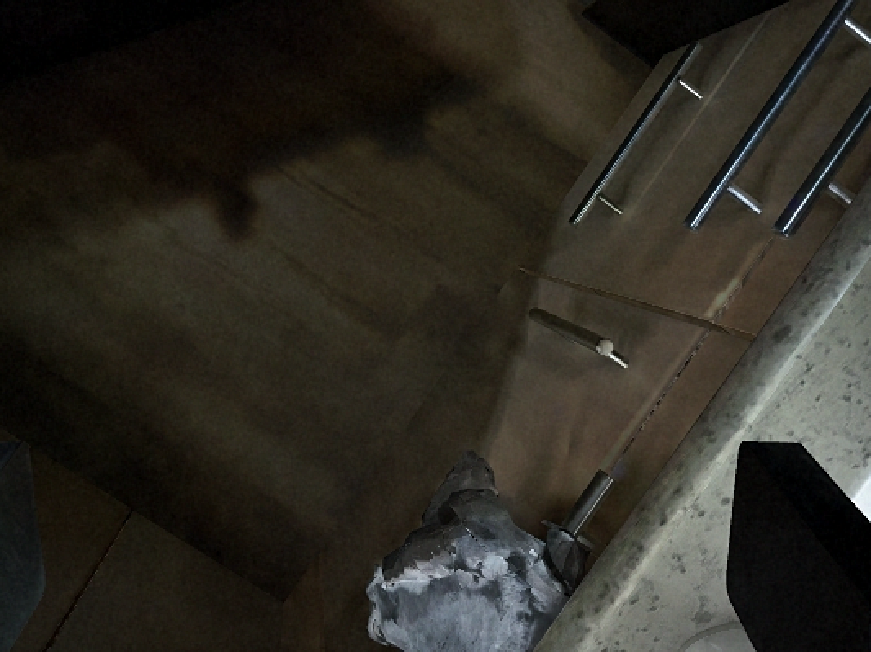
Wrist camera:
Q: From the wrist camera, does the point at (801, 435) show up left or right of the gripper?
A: In the photo, the point at (801, 435) is found to the right of the gripper.
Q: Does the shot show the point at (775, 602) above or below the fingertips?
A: The point at (775, 602) appears below the fingertips in the shot.
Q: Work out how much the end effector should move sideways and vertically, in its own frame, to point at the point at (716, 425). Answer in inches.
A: The sideways and vertical offset from the gripper's axis to the point at (716, 425) is 5.7in right and 4.6in down.
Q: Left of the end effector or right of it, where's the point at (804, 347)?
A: The side of the gripper that the point at (804, 347) is on is the right.
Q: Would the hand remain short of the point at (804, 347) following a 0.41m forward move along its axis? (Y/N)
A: N.
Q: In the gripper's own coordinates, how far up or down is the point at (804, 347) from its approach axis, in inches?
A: For the arm to point straight at the point at (804, 347), its up/down shift in gripper coordinates is 3.2in down.
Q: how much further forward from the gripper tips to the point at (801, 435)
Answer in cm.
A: The forward offset of the point at (801, 435) from the gripper's fingertips along the approach axis is 29.4cm.
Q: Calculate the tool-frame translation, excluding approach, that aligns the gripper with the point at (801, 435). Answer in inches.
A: The alignment correction needed for the point at (801, 435) in the gripper's frame is 7.2in right and 4.8in down.
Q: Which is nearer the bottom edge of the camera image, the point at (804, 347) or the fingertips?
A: The fingertips are closer to the bottom edge than the point at (804, 347).
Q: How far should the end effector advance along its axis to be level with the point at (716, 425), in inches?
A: The point at (716, 425) lies ahead of the gripper tips, along the gripper axis, by 11.7in.
